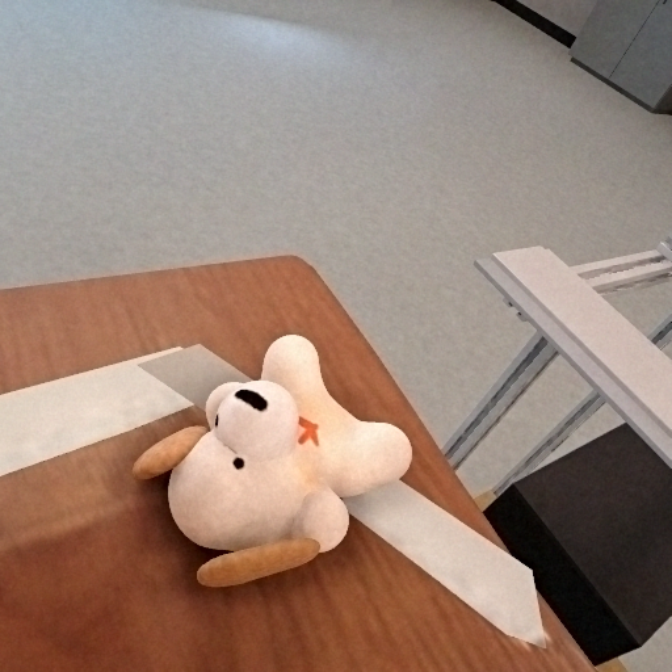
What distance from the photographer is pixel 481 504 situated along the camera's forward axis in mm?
863

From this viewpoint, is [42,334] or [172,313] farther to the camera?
[172,313]

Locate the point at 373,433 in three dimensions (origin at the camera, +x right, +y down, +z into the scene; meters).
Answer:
(0.010, 0.026, 0.144)

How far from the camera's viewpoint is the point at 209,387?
176mm

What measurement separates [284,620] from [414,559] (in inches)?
1.66

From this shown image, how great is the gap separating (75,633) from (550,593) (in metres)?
0.495

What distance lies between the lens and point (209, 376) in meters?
0.179

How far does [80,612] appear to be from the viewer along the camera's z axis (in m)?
0.123

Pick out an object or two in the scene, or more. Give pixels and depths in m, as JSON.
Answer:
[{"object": "puppy doll", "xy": [289, 465], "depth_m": 0.134}]

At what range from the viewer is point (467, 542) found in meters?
0.166

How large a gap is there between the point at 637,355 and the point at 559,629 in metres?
0.152

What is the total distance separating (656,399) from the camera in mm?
240

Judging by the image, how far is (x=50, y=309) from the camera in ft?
0.586

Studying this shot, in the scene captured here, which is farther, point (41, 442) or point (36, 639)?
point (41, 442)

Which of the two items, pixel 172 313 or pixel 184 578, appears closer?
pixel 184 578

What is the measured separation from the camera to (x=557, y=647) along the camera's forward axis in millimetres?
152

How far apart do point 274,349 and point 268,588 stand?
0.063m

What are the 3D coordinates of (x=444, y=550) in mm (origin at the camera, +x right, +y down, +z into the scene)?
(32, 64, 162)
